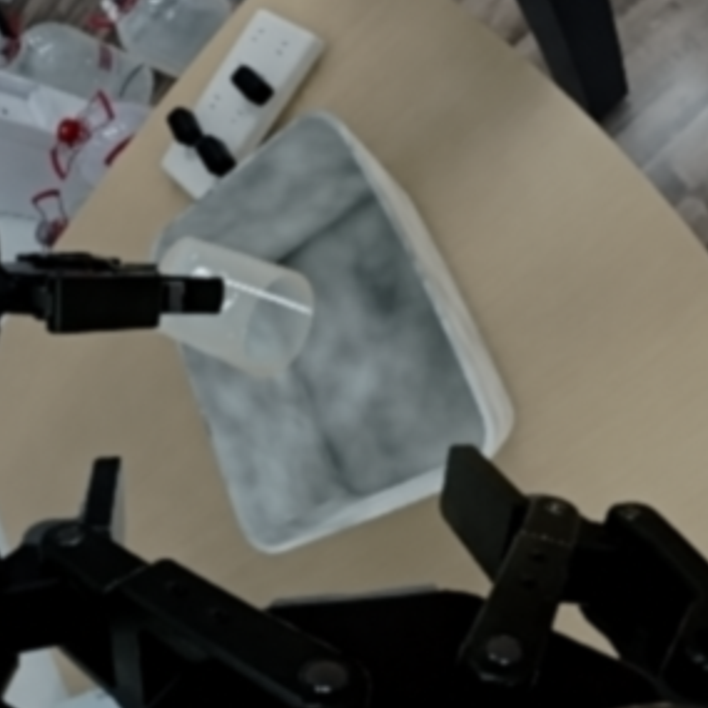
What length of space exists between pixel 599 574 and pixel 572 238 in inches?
17.21

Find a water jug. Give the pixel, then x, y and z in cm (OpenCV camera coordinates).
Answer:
(190, 18), at (-33.3, -79.4, 126.3)

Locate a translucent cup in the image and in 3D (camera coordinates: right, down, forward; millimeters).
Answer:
(250, 342), at (-61, -7, 360)

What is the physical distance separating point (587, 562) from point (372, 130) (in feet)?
1.812

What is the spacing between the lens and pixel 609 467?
488 millimetres

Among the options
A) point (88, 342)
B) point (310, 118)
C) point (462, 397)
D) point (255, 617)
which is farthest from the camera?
point (88, 342)

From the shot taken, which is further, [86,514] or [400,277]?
[400,277]

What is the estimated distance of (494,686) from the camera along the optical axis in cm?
7.0

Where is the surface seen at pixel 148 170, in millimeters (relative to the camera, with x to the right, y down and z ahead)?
(-260, -246, 754)

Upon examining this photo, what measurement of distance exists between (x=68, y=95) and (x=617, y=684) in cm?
189.7

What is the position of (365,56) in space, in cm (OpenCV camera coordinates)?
(2.7, -31.6, 61.1)

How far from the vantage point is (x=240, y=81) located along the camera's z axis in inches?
23.99

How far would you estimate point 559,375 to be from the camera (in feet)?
1.686

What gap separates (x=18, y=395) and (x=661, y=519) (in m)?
0.964

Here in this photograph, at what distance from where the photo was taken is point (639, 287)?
19.09 inches

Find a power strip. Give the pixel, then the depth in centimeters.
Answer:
[243, 86], 60.8 centimeters

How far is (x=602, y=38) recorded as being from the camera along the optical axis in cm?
93.3

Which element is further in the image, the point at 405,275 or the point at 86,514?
the point at 405,275

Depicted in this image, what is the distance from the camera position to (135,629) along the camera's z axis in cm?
8.0

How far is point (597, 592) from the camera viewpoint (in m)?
0.126
